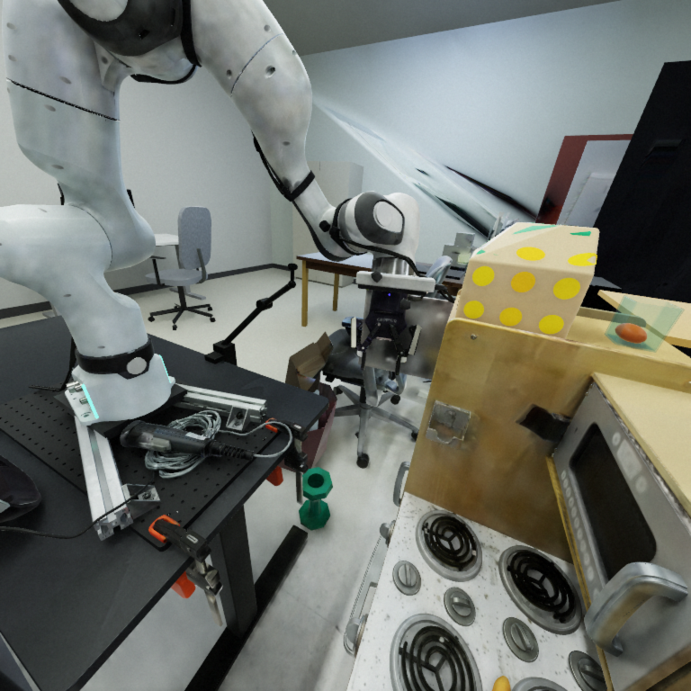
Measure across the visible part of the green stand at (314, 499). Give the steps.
Physical size ≈ 25.0 cm
Edges: (312, 529), (318, 466)
Size in the image = sqrt((318 - 312)^2 + (529 - 466)^2) = 63 px
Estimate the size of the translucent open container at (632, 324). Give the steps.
Physical size ≈ 9.9 cm
Edges: (631, 348), (655, 299)
Size in the image = sqrt((655 - 631)^2 + (348 - 299)^2) = 55 px
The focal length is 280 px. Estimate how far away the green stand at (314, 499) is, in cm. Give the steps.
Depth = focal length * physical size / size in the image = 280 * 25.0 / 63 = 111.1 cm
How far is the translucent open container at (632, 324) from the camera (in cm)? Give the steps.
Depth = focal length * physical size / size in the image = 280 * 9.9 / 55 = 50.4 cm
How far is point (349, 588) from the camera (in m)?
0.971
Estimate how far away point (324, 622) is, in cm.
88.8
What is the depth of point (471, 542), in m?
0.580
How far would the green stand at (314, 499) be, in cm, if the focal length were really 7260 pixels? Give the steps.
Depth = focal length * physical size / size in the image = 7260 * 25.0 / 63 = 2881.0 cm
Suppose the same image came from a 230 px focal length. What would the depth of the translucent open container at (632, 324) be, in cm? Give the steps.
Depth = focal length * physical size / size in the image = 230 * 9.9 / 55 = 41.4 cm
